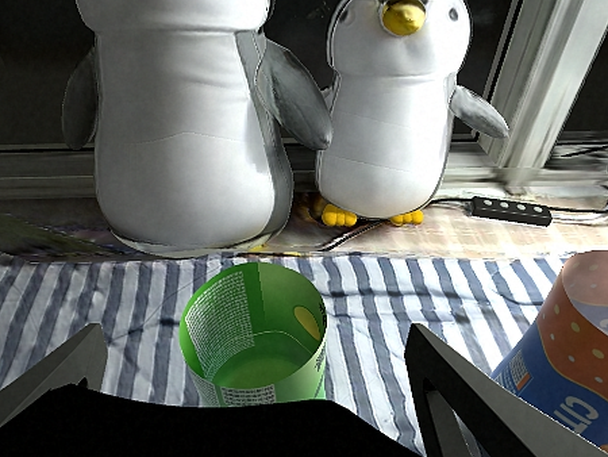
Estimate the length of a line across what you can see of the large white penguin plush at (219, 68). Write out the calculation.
Real size: about 18.0 cm
Opposite edges: (73, 68), (306, 68)
Size in pixels = 306 - 73 = 233 px
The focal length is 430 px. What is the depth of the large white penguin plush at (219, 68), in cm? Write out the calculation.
Depth = focal length * real size / size in pixels = 430 * 18.0 / 233 = 33.2 cm
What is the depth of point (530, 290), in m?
0.331
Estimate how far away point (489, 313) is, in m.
0.316
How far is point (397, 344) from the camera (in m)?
0.299
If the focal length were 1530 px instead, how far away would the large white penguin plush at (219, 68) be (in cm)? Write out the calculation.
Depth = focal length * real size / size in pixels = 1530 * 18.0 / 233 = 118.2 cm
